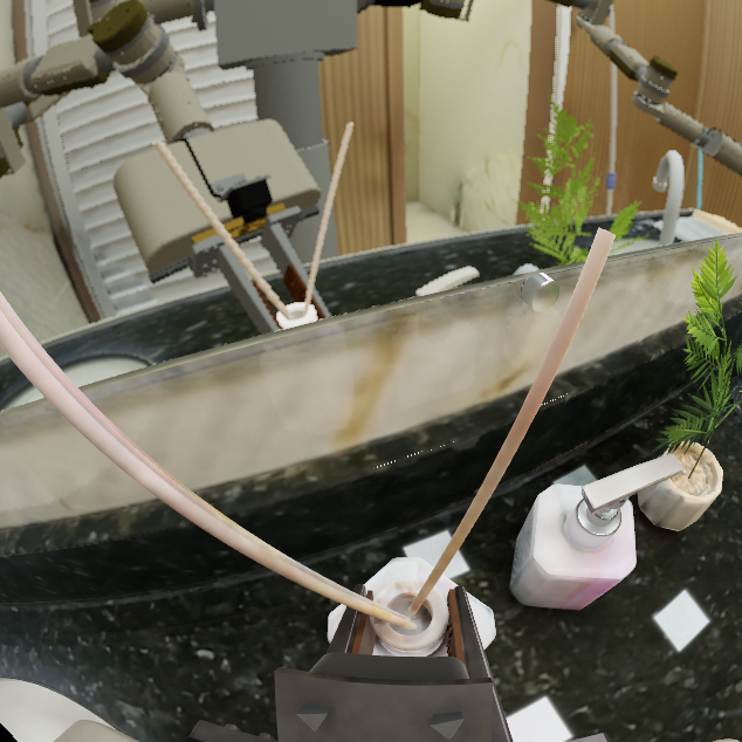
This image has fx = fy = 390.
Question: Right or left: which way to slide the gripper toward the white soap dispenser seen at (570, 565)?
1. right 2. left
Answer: 1.

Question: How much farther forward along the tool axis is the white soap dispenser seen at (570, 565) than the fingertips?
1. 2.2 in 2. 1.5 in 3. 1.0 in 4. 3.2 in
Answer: 2.

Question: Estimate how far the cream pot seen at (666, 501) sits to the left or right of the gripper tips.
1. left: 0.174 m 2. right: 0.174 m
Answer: 2.

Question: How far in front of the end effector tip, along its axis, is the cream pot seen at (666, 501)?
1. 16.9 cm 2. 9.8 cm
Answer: 2.

